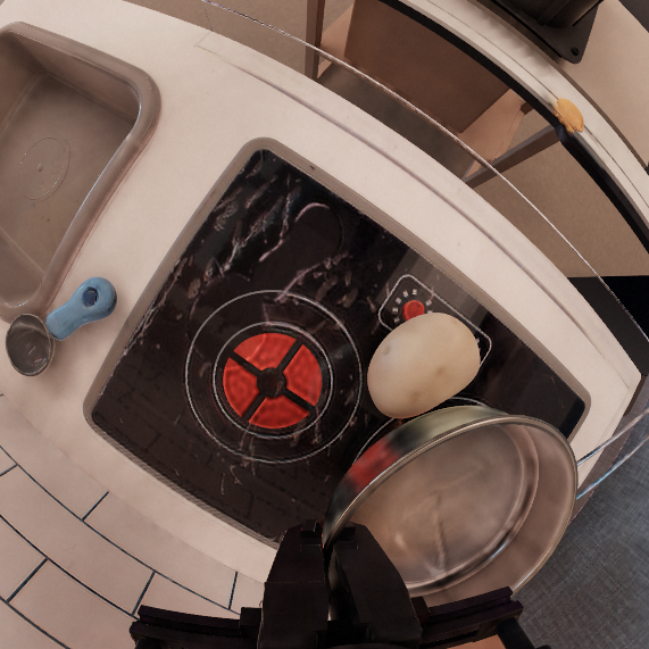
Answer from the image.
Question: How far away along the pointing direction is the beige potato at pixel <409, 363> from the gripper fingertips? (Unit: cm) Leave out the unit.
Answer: 4.0

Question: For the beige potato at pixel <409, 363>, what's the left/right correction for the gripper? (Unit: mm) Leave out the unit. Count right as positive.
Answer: 38

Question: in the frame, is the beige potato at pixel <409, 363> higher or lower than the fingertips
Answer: higher

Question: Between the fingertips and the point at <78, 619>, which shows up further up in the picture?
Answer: the fingertips

